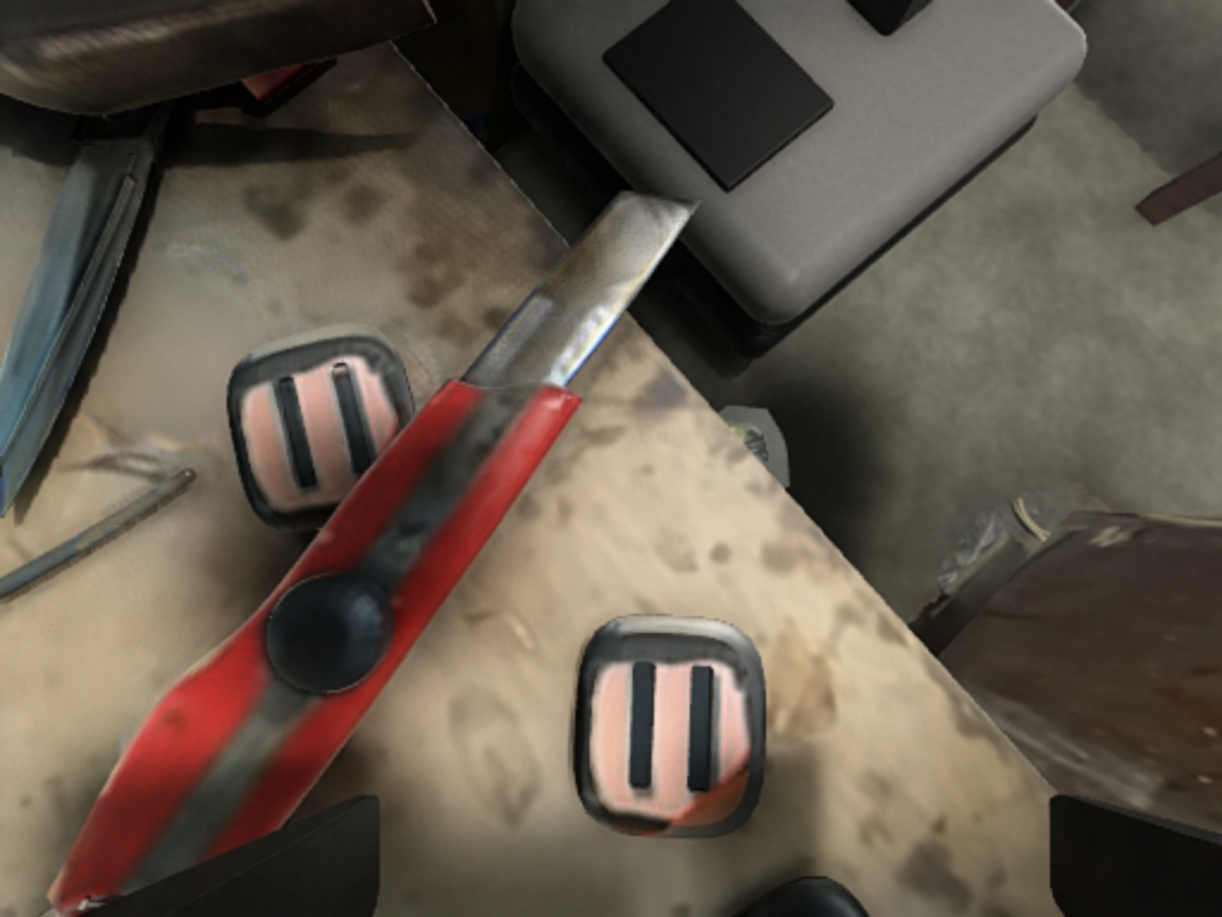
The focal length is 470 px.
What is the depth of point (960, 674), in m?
0.47
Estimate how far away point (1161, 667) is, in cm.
35.0
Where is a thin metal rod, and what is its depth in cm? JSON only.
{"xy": [142, 505], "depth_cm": 10.6}
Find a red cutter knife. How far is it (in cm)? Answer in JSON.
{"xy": [340, 595], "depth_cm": 8.7}
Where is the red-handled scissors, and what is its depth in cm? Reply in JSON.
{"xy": [101, 197], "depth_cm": 10.8}
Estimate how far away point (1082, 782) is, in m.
0.33
